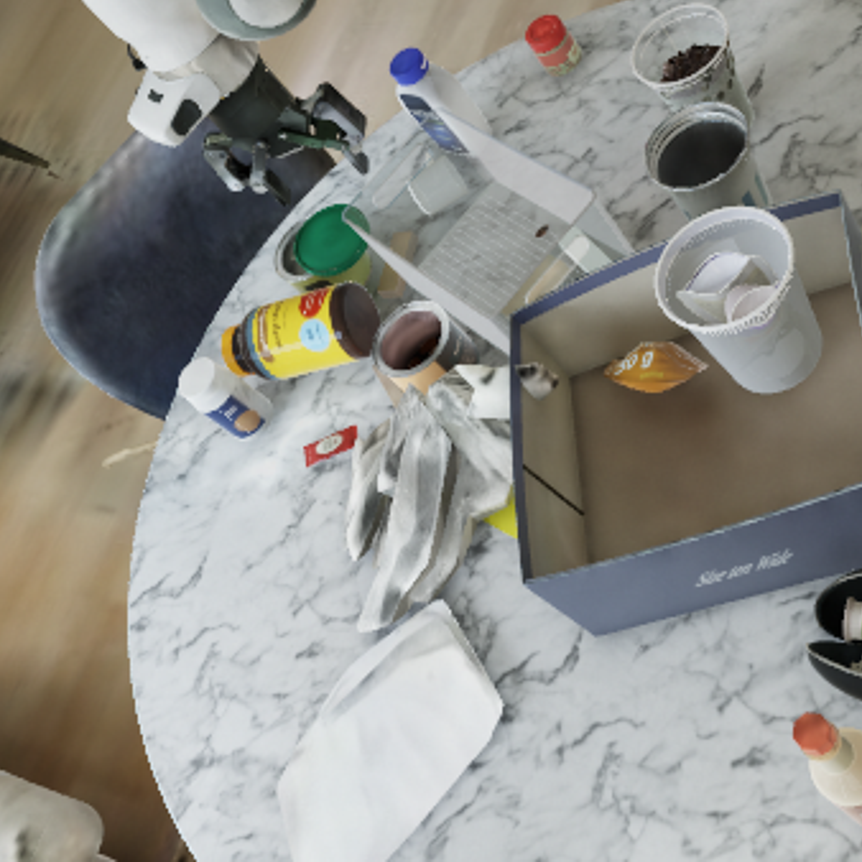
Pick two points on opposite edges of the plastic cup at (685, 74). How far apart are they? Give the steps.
True size: about 8.1 cm
Opposite edges: (648, 86), (731, 61)
Size in the image = sqrt((731 - 648)^2 + (86 - 61)^2) = 87 px
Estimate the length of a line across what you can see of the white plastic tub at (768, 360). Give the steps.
True size: about 16.5 cm
Opposite edges: (683, 227), (818, 361)
Size in the image = sqrt((818 - 683)^2 + (361 - 227)^2) = 190 px
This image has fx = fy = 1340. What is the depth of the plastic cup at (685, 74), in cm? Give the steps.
Distance = focal length * true size / size in the image = 1340 * 8.1 / 87 = 124.8 cm
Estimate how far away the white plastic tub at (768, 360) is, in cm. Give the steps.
Distance = focal length * true size / size in the image = 1340 * 16.5 / 190 = 116.4 cm
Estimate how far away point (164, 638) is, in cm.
133.4
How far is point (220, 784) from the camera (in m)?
1.22
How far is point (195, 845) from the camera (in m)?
1.20
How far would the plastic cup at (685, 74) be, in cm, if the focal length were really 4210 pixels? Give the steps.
Distance = focal length * true size / size in the image = 4210 * 8.1 / 87 = 392.0 cm
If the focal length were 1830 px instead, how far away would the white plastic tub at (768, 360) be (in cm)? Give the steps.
Distance = focal length * true size / size in the image = 1830 * 16.5 / 190 = 158.9 cm
